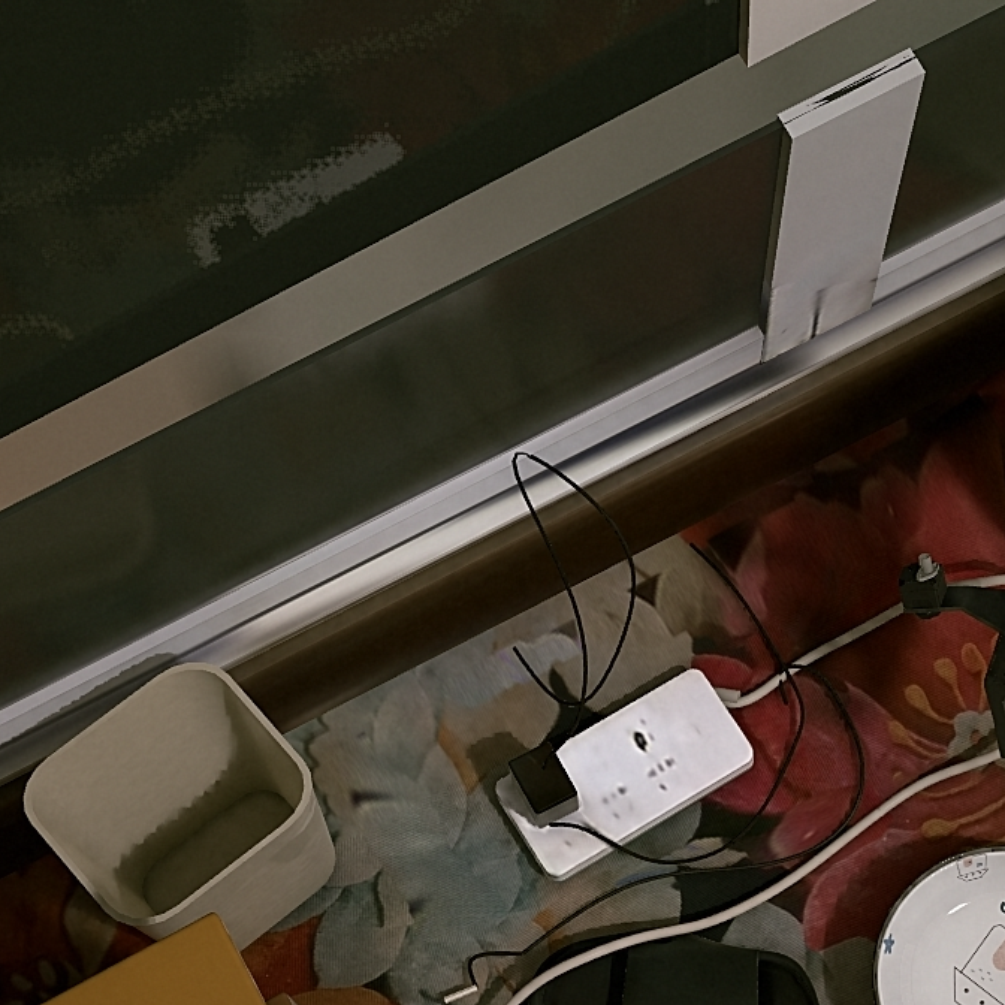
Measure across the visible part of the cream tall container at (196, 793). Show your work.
True size ~ 17.0 cm
Edge pixels: (94, 898), (284, 738)
Apparent size = sqrt((284 - 94)**2 + (898 - 738)**2) = 248 px
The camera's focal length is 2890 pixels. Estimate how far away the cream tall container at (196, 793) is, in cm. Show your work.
Distance = focal length * true size / apparent size = 2890 * 17.0 / 248 = 198.1 cm
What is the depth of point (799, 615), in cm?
220.7
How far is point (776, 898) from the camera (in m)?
2.155
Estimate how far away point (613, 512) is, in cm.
218.6
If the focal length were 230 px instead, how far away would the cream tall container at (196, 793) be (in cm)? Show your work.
Distance = focal length * true size / apparent size = 230 * 17.0 / 248 = 15.8 cm
